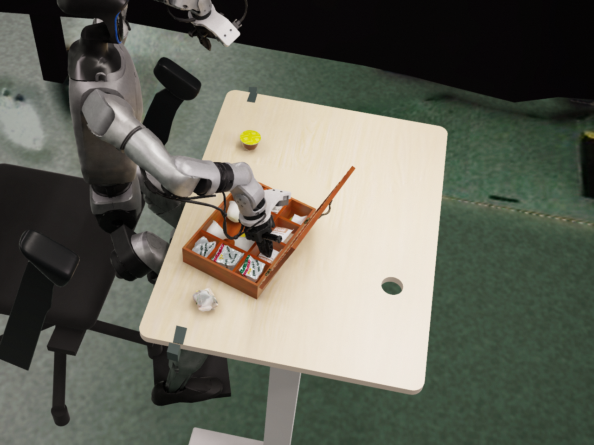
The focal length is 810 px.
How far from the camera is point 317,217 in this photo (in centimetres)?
161.2

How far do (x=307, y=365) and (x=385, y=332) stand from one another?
0.19 metres

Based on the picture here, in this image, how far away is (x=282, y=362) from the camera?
165.5 cm

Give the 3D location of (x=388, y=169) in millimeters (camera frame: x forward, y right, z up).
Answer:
(2036, 231, 134)

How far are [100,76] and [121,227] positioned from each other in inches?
16.77

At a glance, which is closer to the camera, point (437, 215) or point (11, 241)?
point (437, 215)

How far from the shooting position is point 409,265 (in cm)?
184.2

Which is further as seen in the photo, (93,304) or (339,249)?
(93,304)

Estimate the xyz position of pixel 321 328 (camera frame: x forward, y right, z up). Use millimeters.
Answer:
(1716, 53, -225)

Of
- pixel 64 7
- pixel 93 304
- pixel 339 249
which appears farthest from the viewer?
pixel 93 304

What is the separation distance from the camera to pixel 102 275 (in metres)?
2.04

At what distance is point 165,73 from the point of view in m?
1.99

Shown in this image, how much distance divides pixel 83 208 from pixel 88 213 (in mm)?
22

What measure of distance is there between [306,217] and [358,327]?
29.4cm

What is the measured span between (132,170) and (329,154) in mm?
528

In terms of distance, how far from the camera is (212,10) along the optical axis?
197.1cm

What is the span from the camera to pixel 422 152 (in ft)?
6.84

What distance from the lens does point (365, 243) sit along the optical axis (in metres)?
1.88

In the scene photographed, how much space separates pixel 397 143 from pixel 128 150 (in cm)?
80.4

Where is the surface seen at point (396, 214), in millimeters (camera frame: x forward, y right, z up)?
(1940, 239, 19)

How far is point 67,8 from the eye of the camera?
4.958 ft

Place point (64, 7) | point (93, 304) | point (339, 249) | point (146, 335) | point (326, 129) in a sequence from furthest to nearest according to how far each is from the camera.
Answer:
point (326, 129), point (93, 304), point (339, 249), point (146, 335), point (64, 7)

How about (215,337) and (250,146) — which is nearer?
(215,337)
